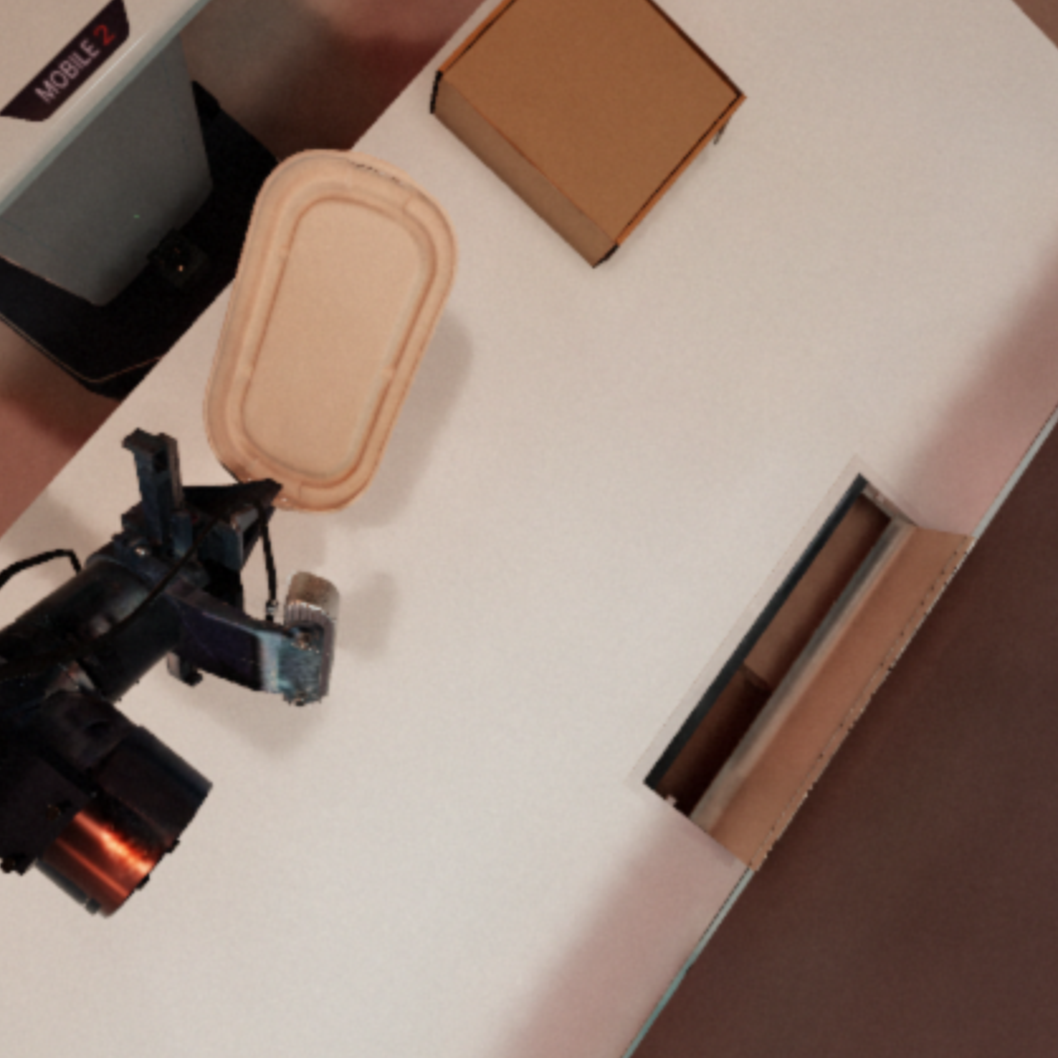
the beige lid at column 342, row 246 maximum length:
19.9 cm.
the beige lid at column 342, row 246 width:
12.1 cm.
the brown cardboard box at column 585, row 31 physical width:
20.9 cm.
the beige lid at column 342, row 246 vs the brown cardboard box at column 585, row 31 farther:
The brown cardboard box.
